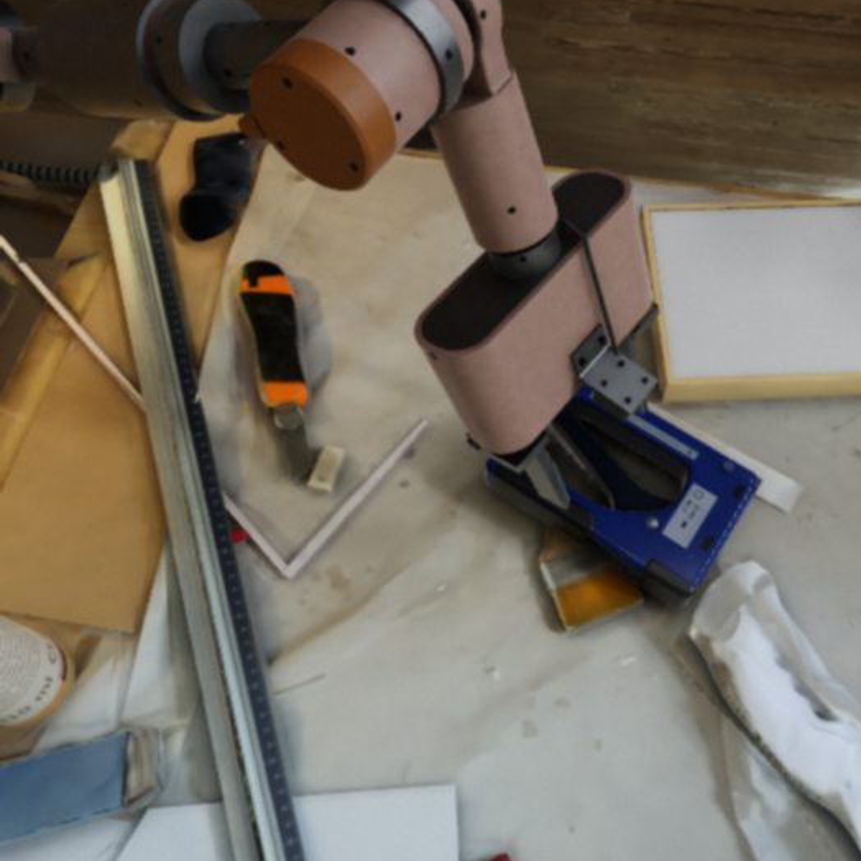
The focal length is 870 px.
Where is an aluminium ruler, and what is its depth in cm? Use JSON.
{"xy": [255, 833], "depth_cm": 51.7}
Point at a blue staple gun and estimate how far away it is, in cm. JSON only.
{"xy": [626, 536], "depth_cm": 58.6}
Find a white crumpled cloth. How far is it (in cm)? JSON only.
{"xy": [768, 663], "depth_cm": 56.3}
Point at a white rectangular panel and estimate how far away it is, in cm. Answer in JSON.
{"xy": [717, 321], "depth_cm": 68.2}
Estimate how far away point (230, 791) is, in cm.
52.8
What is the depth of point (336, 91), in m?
0.290
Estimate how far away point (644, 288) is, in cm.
50.0
